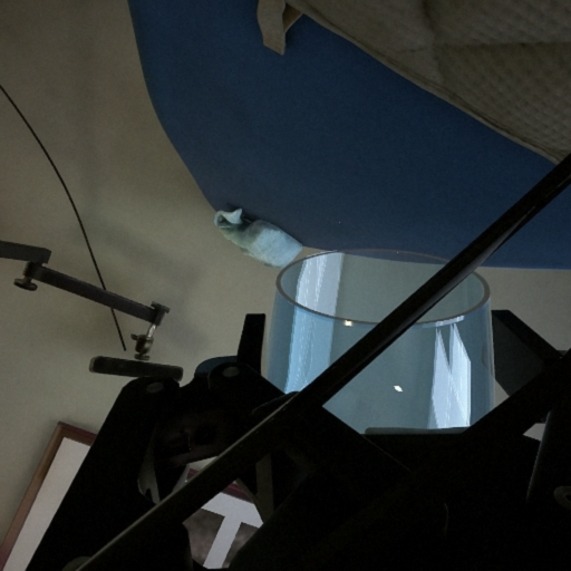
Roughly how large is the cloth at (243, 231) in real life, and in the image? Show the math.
Physical size ~ 14.6 cm
Edges: (214, 216), (294, 258)
Size in the image = sqrt((294 - 214)**2 + (258 - 216)**2) = 90 px
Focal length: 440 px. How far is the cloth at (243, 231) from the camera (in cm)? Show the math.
Depth = focal length * physical size / size in the image = 440 * 14.6 / 90 = 71.4 cm
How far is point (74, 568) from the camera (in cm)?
6.4
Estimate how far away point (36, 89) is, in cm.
87.3
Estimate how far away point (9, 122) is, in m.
0.87
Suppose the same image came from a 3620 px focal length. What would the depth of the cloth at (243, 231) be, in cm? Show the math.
Depth = focal length * physical size / size in the image = 3620 * 14.6 / 90 = 587.2 cm
